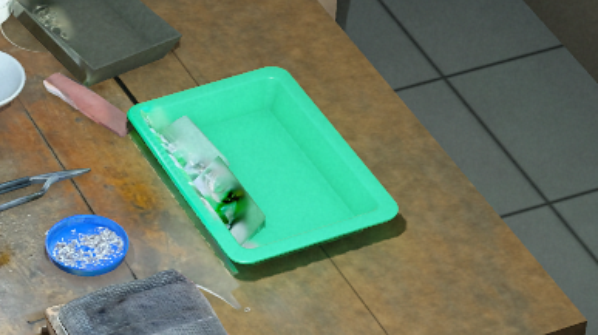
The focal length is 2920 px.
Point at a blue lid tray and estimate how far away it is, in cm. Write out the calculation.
Position in the image: (61, 232)
Opposite edges: (46, 245), (127, 245)
Size in pixels = 127 - 46 = 81 px
Physical size ≈ 8.1 cm
Depth = focal length × physical size / size in pixels = 2920 × 8.1 / 81 = 292.0 cm
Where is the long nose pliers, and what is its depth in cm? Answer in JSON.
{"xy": [0, 189], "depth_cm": 298.9}
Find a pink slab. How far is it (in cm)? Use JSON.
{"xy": [119, 124], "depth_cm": 307.6}
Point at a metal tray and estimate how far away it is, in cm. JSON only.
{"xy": [76, 31], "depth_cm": 321.0}
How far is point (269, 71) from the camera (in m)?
3.095
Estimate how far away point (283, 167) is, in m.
3.025
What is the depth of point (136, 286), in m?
2.827
